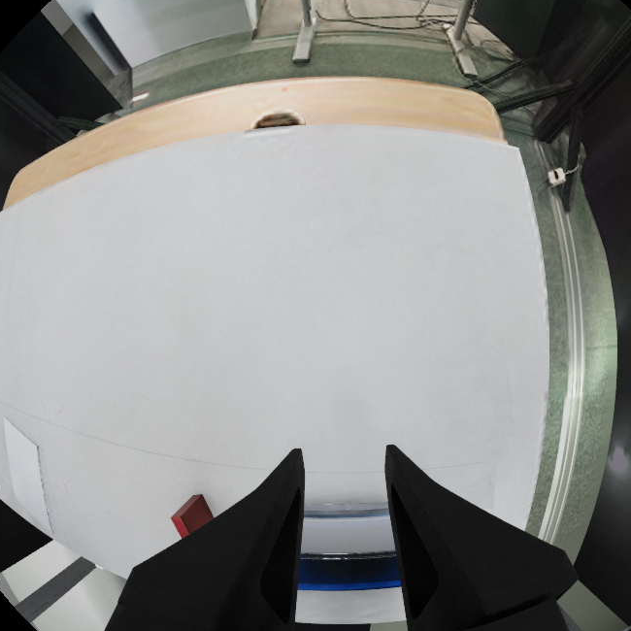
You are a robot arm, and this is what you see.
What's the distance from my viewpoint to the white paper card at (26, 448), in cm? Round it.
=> 23 cm from the camera.
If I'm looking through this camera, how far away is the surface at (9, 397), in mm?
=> Approximately 243 mm.
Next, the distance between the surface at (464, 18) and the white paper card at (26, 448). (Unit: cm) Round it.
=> approx 190 cm
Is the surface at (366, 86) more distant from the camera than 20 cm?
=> Yes
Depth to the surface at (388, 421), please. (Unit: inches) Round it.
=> It's roughly 8 in from the lens.
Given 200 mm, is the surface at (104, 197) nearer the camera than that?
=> No
